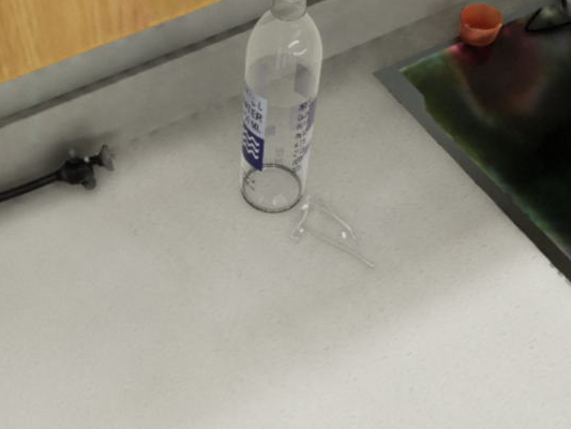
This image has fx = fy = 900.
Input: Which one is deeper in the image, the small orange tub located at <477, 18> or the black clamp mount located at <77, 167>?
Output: The small orange tub
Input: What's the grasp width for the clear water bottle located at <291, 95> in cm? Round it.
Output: 7 cm
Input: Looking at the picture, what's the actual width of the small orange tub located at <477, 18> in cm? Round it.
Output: 5 cm
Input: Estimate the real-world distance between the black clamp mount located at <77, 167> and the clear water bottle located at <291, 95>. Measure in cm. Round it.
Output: 28 cm
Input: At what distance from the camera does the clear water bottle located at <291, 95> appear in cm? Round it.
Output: 86 cm
